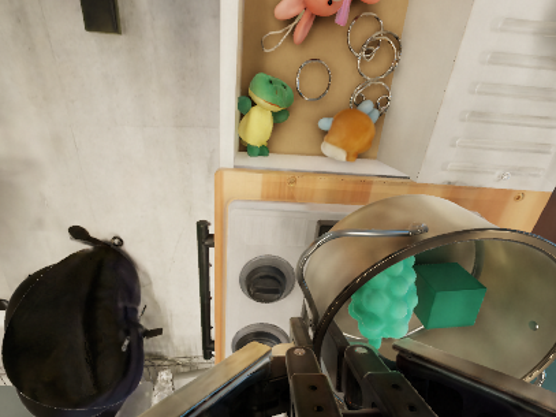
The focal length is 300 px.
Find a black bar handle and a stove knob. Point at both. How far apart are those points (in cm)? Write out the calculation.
Black bar handle: pixel (204, 272), depth ≈ 34.3 cm
Stove knob: pixel (272, 290), depth ≈ 24.9 cm
Difference in the image plane ≈ 7.5 cm
Depth difference = 34.3 - 24.9 = 9.4 cm
Total distance = √(difference in the image plane² + depth difference²) = √(7.5² + 9.4²) = 12.0 cm
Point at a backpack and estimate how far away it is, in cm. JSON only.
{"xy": [90, 358], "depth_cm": 72.6}
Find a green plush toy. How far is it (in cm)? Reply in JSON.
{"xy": [253, 127], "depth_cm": 27.1}
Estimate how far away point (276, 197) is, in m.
0.245
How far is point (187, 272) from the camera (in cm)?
94.3
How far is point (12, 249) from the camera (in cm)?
88.8
